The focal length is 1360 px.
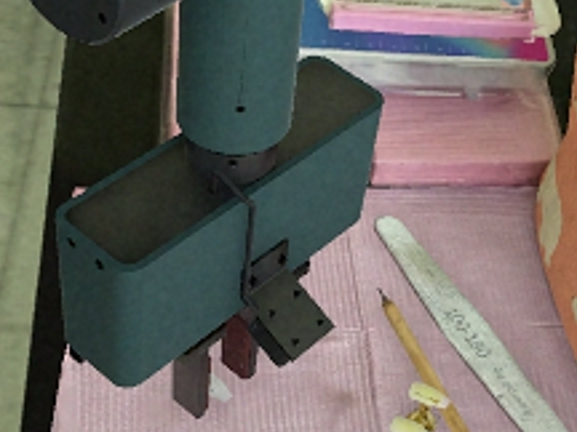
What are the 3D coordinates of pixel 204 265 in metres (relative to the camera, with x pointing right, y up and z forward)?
(-0.033, -0.020, 0.553)

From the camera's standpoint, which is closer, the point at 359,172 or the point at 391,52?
the point at 359,172

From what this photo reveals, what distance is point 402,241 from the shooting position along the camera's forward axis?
0.772 metres

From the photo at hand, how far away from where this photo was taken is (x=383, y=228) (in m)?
0.779

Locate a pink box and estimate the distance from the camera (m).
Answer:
(423, 17), 0.803 m

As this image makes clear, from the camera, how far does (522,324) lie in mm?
741

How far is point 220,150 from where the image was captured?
0.534 meters

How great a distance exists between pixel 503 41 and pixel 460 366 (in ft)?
0.697

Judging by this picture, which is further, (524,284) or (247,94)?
(524,284)

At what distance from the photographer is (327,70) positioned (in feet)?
1.999

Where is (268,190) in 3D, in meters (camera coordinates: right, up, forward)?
(-0.008, 0.010, 0.559)

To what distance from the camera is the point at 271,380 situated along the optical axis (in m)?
0.704

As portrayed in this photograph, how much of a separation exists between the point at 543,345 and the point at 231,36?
315mm

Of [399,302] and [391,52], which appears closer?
[399,302]

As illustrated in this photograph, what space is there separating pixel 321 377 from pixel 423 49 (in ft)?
0.704

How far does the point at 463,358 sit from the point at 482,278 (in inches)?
2.42

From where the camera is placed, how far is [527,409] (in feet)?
2.286

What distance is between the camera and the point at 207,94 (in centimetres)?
51.7

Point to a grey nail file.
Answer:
(431,286)
